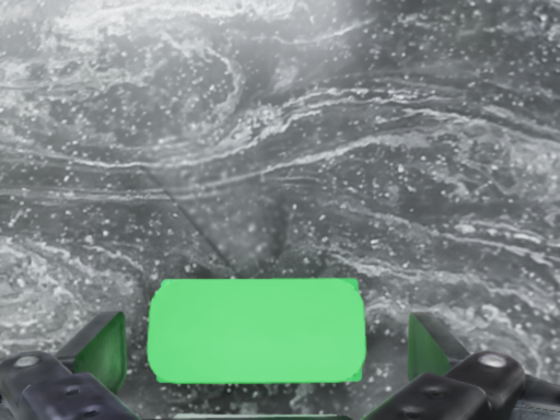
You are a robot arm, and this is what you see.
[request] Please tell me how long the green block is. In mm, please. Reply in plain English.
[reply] Tip to tip, the green block measures about 59mm.
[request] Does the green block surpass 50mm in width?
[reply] No
